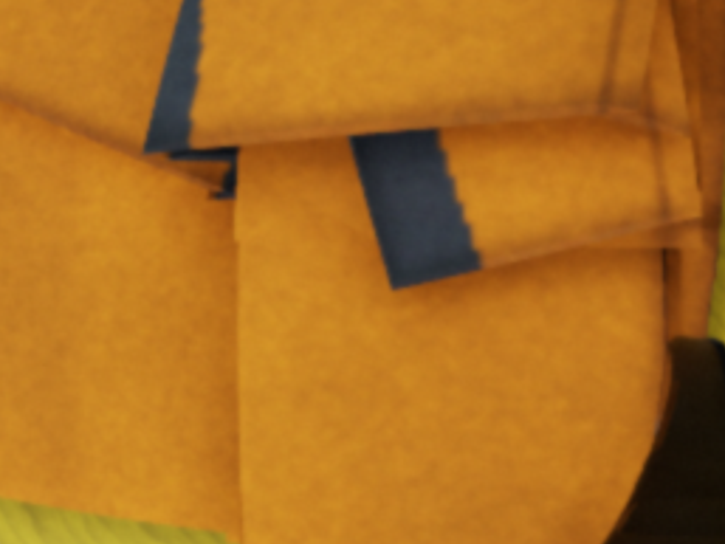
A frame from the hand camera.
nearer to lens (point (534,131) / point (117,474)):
Point (534,131)
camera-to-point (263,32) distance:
15.6 cm
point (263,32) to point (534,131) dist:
5.0 cm
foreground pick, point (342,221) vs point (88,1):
Point (342,221)
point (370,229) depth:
16.4 cm
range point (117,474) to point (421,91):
11.0 cm
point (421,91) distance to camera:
14.7 cm
